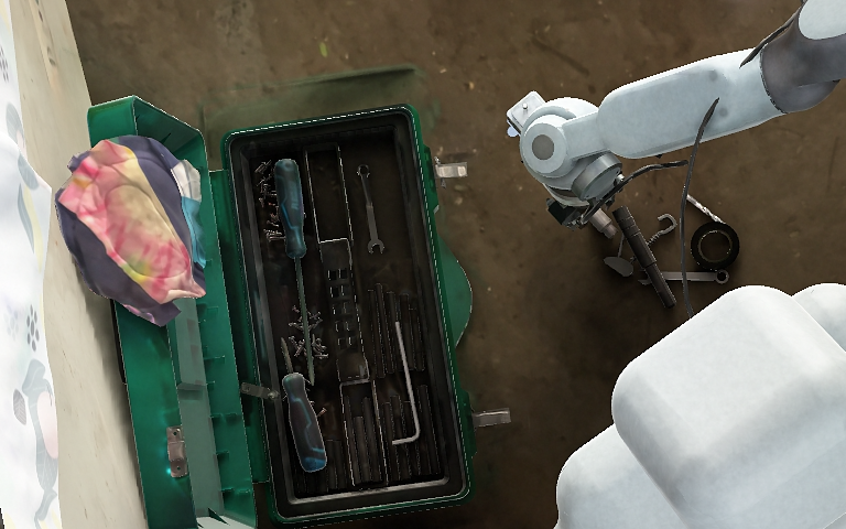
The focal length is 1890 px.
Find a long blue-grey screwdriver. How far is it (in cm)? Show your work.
Position in the image: (284, 193)
Edges: (284, 158), (313, 379)
Size in pixels = sqrt((313 - 284)^2 + (379 - 158)^2) = 223 px
Physical size: about 25.5 cm
Distance from the camera = focal length * physical size / size in pixels = 1890 * 25.5 / 223 = 216.1 cm
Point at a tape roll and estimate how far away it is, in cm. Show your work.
Position in the image: (711, 265)
Edges: (690, 245), (739, 245)
Size in pixels = 739 - 690 = 49 px
Physical size: about 5.7 cm
Distance from the camera = focal length * physical size / size in pixels = 1890 * 5.7 / 49 = 219.9 cm
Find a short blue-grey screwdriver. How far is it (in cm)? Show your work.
Position in the image: (300, 422)
Edges: (282, 337), (316, 470)
Size in pixels = sqrt((316 - 282)^2 + (470 - 337)^2) = 137 px
Physical size: about 15.7 cm
Distance from the camera = focal length * physical size / size in pixels = 1890 * 15.7 / 137 = 216.6 cm
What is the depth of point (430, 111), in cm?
232.4
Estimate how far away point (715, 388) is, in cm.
120.6
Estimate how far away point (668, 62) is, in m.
2.30
